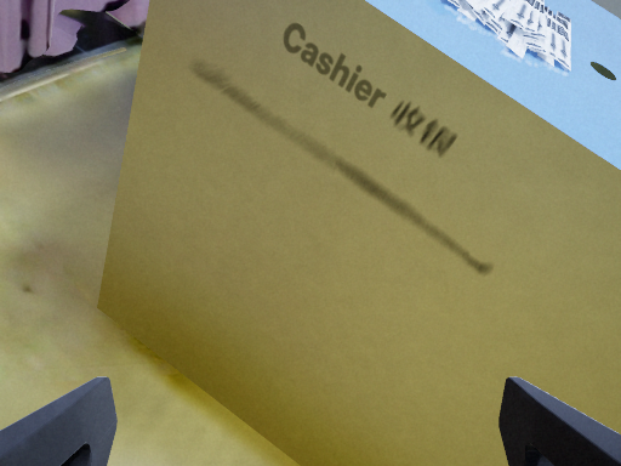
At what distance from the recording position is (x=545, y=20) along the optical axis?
73.6 cm

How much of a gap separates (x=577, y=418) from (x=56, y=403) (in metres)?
0.097

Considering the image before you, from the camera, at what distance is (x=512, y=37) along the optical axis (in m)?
0.677

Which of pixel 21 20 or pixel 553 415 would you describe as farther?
pixel 21 20

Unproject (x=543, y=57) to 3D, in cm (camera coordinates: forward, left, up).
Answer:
(68.1, -29.2, 21.9)

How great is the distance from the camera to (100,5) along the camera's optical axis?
1.659 meters

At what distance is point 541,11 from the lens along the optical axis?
76.1 cm

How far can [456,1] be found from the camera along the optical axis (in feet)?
2.242

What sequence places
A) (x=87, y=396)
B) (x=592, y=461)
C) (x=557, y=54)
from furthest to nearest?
1. (x=557, y=54)
2. (x=87, y=396)
3. (x=592, y=461)

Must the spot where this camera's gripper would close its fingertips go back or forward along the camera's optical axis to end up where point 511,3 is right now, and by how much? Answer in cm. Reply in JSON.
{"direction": "forward", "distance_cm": 61.5}

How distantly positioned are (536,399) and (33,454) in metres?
0.092

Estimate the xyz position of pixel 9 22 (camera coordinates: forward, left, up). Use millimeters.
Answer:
(1439, 797, 556)

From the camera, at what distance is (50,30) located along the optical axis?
1.550 meters

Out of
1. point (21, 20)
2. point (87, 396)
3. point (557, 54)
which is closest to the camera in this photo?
point (87, 396)

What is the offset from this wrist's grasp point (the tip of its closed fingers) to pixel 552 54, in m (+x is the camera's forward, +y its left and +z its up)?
(0.569, -0.309, 0.266)

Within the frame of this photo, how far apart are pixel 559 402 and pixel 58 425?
0.309 ft

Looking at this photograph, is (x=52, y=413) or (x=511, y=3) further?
(x=511, y=3)

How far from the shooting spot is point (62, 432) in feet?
0.328

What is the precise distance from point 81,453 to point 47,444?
0.019 m

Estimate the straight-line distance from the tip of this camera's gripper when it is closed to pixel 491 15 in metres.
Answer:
0.678

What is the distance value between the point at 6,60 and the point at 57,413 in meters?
1.708

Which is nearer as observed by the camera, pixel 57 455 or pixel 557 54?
pixel 57 455

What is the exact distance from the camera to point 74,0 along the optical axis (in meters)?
1.682

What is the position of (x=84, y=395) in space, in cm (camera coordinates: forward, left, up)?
(11.0, 4.5, -3.3)

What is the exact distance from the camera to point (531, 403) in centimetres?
10.8

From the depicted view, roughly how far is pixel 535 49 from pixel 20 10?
4.379 feet

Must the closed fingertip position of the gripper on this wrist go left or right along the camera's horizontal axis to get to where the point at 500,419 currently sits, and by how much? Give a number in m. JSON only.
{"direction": "right", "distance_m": 0.045}
